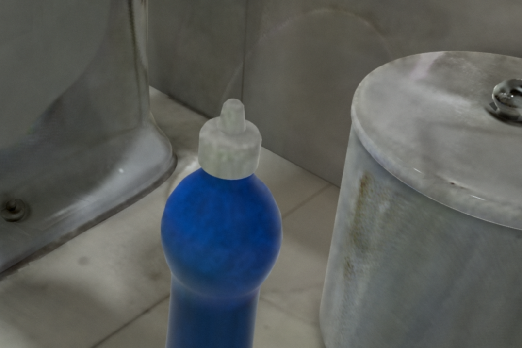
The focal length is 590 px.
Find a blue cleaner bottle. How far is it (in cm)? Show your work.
Pixel: (209, 213)
Endpoints: (164, 257), (277, 257)
Apparent size = 277 - 164 = 113 px
Actual size ≈ 6.1 cm
Depth = focal length * actual size / apparent size = 590 * 6.1 / 113 = 31.8 cm
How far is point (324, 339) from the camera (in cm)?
50.7
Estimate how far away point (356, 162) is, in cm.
40.2
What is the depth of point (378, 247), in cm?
39.4
